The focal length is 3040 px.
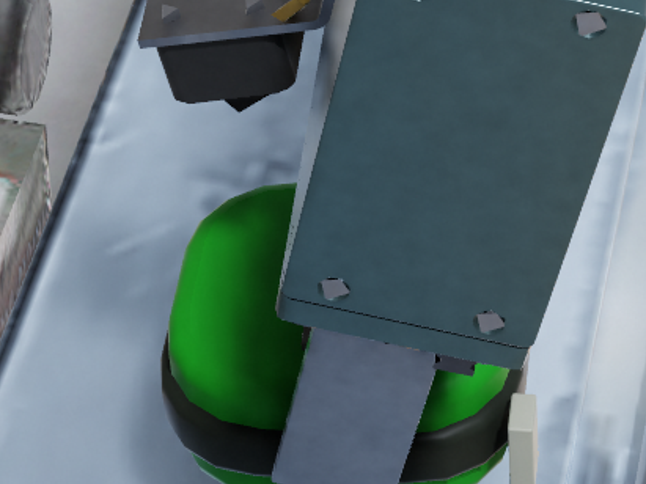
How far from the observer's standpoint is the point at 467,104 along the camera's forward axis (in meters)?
0.476

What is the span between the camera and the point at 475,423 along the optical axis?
1.966 feet

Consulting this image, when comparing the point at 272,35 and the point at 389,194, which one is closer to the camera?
the point at 389,194

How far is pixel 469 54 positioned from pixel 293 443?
14.3 centimetres

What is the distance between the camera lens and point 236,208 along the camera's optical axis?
0.633 m

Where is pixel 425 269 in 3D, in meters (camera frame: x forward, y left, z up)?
(0.503, -0.017, -0.005)

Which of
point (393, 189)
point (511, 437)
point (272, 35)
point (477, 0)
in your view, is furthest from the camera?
point (511, 437)

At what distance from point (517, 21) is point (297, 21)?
3.70 inches

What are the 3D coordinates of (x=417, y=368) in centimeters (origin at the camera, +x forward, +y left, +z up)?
(56.9, -1.8, -2.4)

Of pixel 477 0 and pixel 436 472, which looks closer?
pixel 477 0

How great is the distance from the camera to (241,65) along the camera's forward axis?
0.561m

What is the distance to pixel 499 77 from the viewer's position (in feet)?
1.548

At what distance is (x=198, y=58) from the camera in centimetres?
56.1

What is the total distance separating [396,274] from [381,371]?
0.069m

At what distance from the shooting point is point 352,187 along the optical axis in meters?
0.492

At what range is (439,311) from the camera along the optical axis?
0.510 m

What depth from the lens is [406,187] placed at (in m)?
0.490

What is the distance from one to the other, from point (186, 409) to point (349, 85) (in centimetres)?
14.6

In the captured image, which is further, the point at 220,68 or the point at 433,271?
the point at 220,68

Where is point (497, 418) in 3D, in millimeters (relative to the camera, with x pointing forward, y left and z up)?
(602, -34, -35)

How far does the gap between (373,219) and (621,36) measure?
0.057 m

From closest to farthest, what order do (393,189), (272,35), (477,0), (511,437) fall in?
1. (477,0)
2. (393,189)
3. (272,35)
4. (511,437)

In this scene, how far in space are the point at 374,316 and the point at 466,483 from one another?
10.8cm
